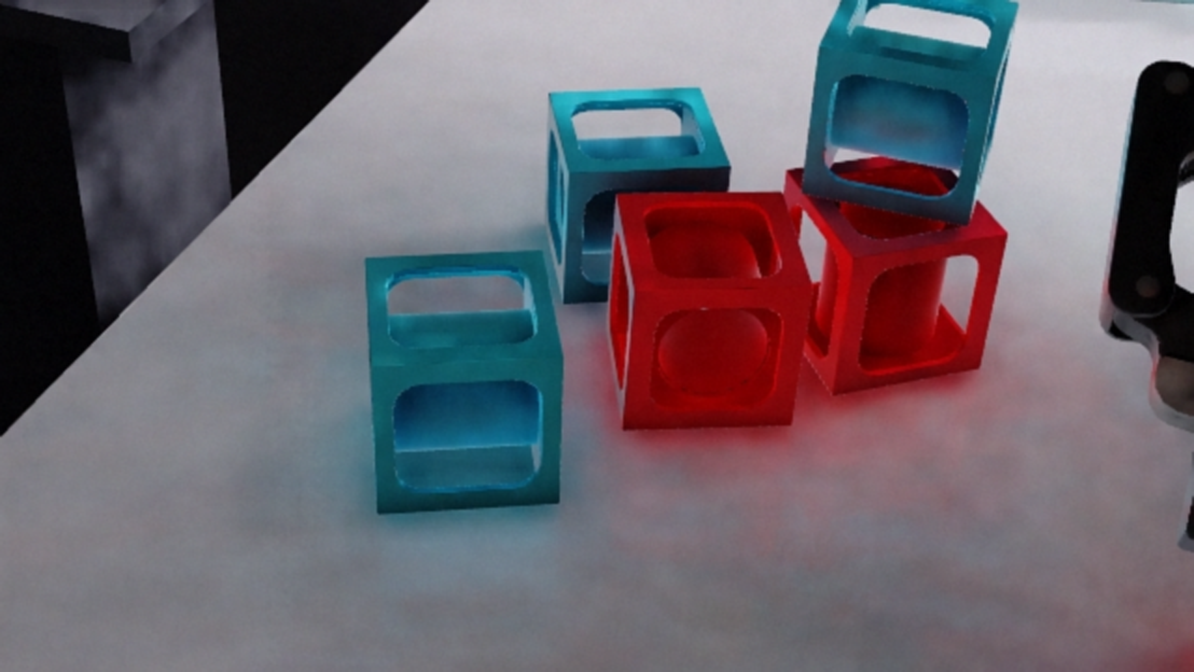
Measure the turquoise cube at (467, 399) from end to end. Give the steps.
Real span ~ 6.3 cm
Endpoints: (461, 253), (472, 509)
Span in the image = sqrt((472 - 461)**2 + (509 - 253)**2) = 256 px
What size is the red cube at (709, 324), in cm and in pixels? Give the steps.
Real span ~ 6.2 cm
Endpoints: (708, 192), (711, 427)
Span in the image = sqrt((711 - 708)**2 + (427 - 192)**2) = 235 px
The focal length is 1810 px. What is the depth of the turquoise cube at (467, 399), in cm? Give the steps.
Distance = focal length * real span / span in the image = 1810 * 6.3 / 256 = 44.5 cm
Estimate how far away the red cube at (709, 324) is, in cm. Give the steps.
Distance = focal length * real span / span in the image = 1810 * 6.2 / 235 = 47.8 cm
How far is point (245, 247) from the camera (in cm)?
53.0
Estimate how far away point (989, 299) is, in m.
0.48
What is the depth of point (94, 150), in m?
0.72
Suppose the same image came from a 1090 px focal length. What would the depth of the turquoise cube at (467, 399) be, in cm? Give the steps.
Distance = focal length * real span / span in the image = 1090 * 6.3 / 256 = 26.8 cm
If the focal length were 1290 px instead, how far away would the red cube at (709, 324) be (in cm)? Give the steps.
Distance = focal length * real span / span in the image = 1290 * 6.2 / 235 = 34.0 cm
